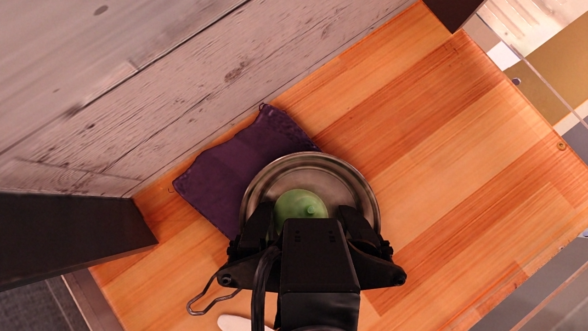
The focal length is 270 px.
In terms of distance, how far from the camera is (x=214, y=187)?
21.7 centimetres

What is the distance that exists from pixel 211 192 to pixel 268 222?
0.223 feet

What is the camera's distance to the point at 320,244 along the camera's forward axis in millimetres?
113

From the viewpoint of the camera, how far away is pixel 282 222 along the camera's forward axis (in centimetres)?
18.4

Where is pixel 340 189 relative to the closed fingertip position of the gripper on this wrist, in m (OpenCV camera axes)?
(0.029, -0.021, 0.008)

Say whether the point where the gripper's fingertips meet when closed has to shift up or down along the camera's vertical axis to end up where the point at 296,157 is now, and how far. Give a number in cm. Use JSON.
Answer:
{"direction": "up", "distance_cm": 4.6}

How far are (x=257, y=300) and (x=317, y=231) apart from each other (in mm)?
41

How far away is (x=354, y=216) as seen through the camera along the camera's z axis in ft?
0.598

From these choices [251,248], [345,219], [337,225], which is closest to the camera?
[337,225]

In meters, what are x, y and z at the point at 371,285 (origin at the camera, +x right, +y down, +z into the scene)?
(0.042, 0.065, 0.145)

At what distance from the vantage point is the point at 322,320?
0.318 feet

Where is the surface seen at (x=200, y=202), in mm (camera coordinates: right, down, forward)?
(-75, 30, 215)

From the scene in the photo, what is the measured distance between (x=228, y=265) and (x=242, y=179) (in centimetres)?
8.6

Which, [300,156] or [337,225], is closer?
[337,225]

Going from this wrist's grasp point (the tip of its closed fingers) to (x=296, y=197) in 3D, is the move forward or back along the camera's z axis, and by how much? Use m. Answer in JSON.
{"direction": "back", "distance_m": 0.022}

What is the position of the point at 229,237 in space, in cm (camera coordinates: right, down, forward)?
(-5.2, 5.8, 21.4)

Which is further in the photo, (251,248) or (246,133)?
(246,133)

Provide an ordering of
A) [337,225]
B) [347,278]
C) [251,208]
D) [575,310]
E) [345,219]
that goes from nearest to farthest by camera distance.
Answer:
[347,278] → [337,225] → [345,219] → [251,208] → [575,310]

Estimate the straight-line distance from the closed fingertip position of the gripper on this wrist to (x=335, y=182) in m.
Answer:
0.037

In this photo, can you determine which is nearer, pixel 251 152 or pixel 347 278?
pixel 347 278

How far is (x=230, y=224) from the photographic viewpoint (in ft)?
0.697

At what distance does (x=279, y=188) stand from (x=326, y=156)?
50 millimetres

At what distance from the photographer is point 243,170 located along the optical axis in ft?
0.719

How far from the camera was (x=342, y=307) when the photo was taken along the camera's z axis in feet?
0.311

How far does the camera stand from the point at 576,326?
1.248 feet
